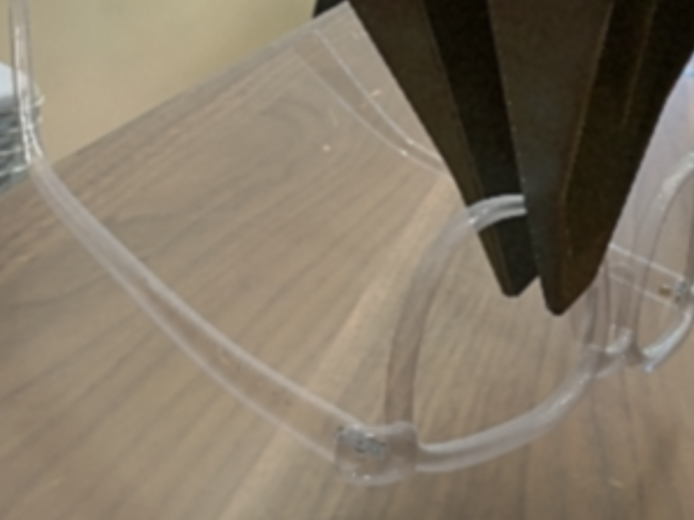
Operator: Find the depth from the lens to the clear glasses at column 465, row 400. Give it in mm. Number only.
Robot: 199
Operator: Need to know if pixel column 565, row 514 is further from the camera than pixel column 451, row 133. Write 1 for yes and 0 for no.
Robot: 1
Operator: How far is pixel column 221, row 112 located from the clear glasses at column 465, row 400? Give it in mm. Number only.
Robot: 274
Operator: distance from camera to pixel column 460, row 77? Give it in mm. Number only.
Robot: 190
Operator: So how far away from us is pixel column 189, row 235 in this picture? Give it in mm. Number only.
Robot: 345
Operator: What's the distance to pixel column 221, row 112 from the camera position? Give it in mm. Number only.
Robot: 451
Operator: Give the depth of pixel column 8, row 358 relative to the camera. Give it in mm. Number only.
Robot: 268
